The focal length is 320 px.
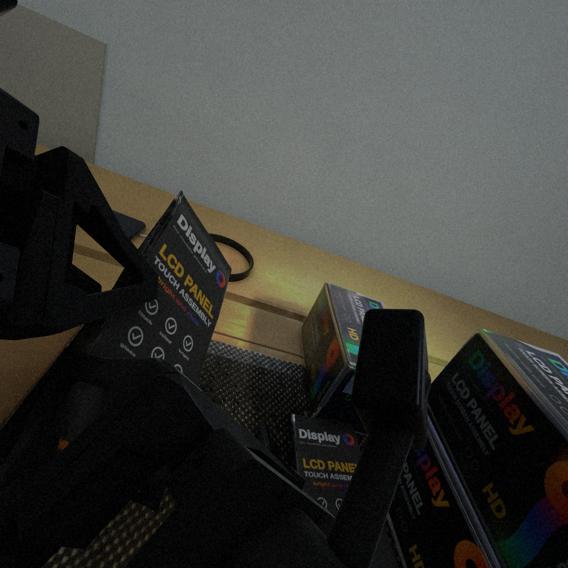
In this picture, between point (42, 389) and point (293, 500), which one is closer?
point (293, 500)

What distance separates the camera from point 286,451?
353 mm

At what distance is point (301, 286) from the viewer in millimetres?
682

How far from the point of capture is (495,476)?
0.253 meters

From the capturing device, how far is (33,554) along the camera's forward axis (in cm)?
8.1

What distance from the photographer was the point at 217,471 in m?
0.078

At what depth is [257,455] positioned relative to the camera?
0.313 feet

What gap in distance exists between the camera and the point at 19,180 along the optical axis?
0.110 meters

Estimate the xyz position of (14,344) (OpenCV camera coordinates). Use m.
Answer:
(-0.205, 0.046, 0.248)

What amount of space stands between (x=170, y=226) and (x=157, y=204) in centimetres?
57.4

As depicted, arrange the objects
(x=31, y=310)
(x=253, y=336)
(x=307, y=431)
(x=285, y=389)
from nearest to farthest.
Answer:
1. (x=31, y=310)
2. (x=307, y=431)
3. (x=285, y=389)
4. (x=253, y=336)

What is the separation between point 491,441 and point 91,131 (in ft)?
3.023

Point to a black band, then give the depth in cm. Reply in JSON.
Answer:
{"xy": [227, 240], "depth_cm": 69.7}

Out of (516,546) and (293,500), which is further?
(516,546)

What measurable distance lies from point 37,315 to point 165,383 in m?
0.047

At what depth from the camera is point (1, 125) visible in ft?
0.284

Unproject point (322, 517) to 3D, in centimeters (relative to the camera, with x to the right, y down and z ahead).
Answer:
(1.5, 9.2, 12.8)

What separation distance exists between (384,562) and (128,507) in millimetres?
222
